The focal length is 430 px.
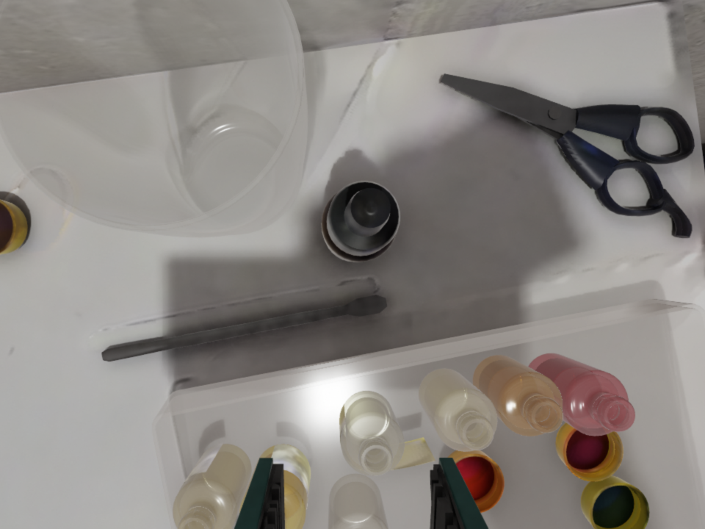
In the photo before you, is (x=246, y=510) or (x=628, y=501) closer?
(x=246, y=510)

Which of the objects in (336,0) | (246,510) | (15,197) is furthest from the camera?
(15,197)

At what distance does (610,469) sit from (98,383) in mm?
239

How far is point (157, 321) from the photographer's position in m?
0.202

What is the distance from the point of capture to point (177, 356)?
0.664ft

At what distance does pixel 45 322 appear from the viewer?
0.199 m

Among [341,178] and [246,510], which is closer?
[246,510]

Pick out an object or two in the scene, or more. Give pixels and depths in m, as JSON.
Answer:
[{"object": "metal spatula", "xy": [311, 317], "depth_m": 0.199}, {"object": "black handled scissors", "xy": [598, 164], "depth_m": 0.203}, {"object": "small pink bottle", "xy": [597, 402], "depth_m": 0.164}]

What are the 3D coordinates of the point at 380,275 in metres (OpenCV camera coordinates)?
(0.013, 0.005, 0.206)

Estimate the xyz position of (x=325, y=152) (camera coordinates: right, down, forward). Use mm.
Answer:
(-13, -53, 205)

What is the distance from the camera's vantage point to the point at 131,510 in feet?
0.663

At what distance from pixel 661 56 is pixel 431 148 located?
0.117 meters

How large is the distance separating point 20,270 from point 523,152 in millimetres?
244

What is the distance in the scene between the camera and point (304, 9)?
16.5 centimetres

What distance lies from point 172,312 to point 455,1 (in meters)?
0.183

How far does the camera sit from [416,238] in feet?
0.679

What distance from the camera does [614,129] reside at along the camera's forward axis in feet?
0.671

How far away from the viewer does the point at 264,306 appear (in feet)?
0.669
